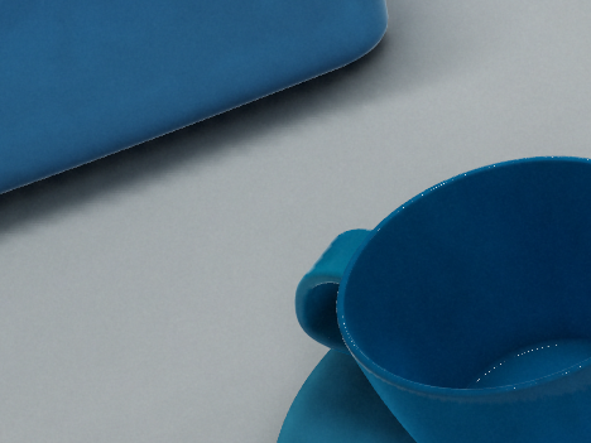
Question: Estimate the distance between the camera and the blue mug at [563, 340].
[a] 22 cm
[b] 16 cm
Answer: [a] 22 cm

Question: If I'm looking through this camera, how far away is the point at [355, 292]?
[a] 29 cm
[b] 20 cm
Answer: [b] 20 cm

Question: Determine whether the point at [178, 255] or the point at [571, 174] is closer to the camera.
[a] the point at [178, 255]
[b] the point at [571, 174]
Answer: [b] the point at [571, 174]

Question: If you measured straight from the blue mug at [563, 340] to the point at [571, 174] with a ruler, what would you get?
[a] 6 cm
[b] 2 cm
[c] 4 cm
Answer: [c] 4 cm

Question: distance camera the point at [455, 370]
[a] 22 cm
[b] 11 cm
Answer: [a] 22 cm

Question: Please estimate how far the point at [493, 179] lies from the point at [553, 298].
[a] 3 cm
[b] 1 cm
Answer: [a] 3 cm

Question: please estimate depth for the point at [493, 179]
[a] 15 cm
[b] 21 cm
[c] 10 cm
Answer: [b] 21 cm

